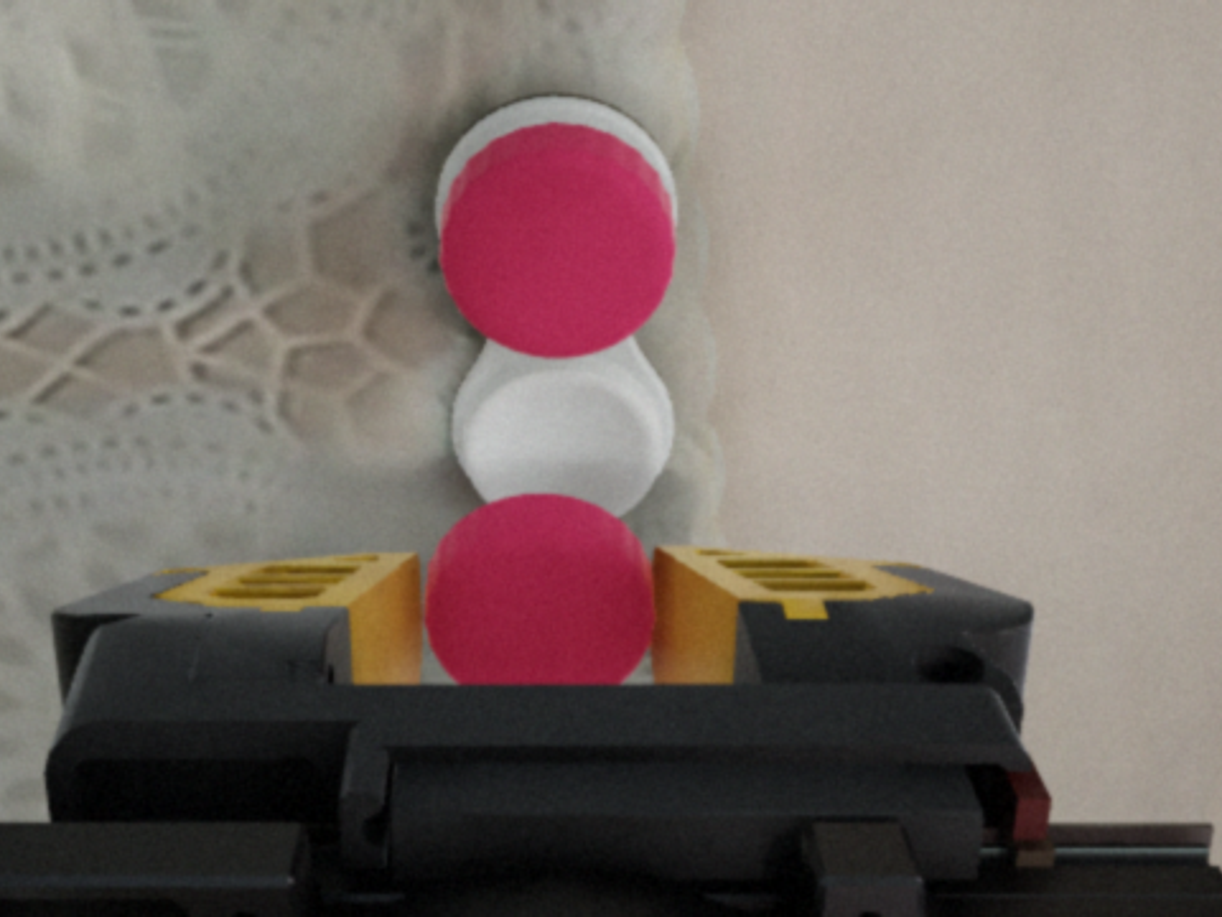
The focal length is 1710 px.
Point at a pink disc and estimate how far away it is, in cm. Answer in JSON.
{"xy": [523, 610], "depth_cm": 20.5}
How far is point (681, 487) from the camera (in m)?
0.240
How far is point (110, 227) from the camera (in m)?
0.218
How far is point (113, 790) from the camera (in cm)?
12.8
